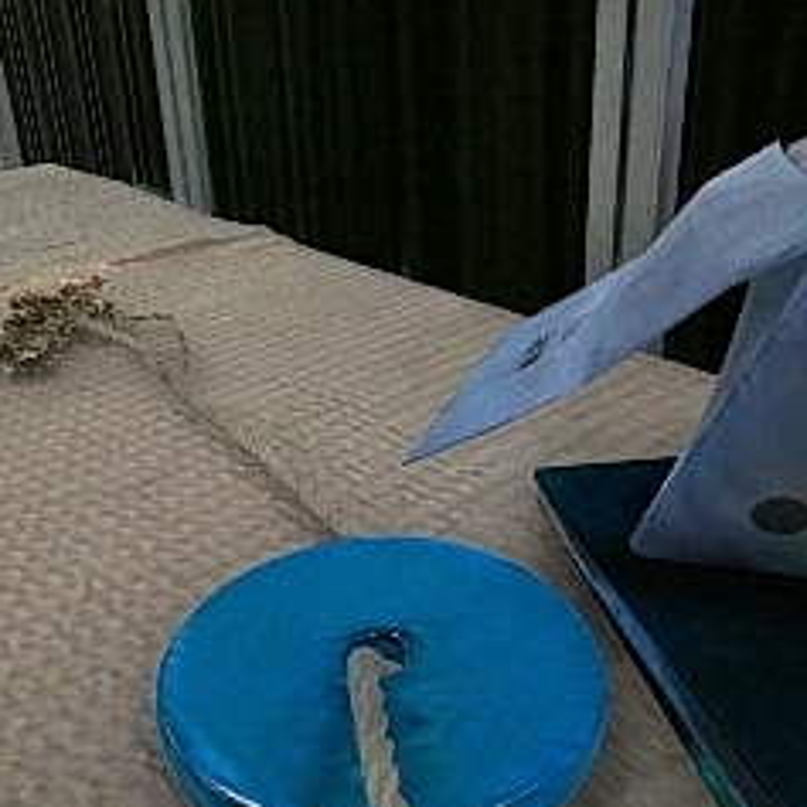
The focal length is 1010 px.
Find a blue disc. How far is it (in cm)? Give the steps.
Position in the image: (243, 699)
Edge pixels: (154, 708), (605, 708)
Span in pixels = 605 − 154 = 451 px
Actual span ≈ 9.9 cm
Distance = focal length × actual span / span in pixels = 1010 × 9.9 / 451 = 22.2 cm
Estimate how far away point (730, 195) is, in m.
0.263
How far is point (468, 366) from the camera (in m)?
0.436
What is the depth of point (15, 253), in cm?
68.4
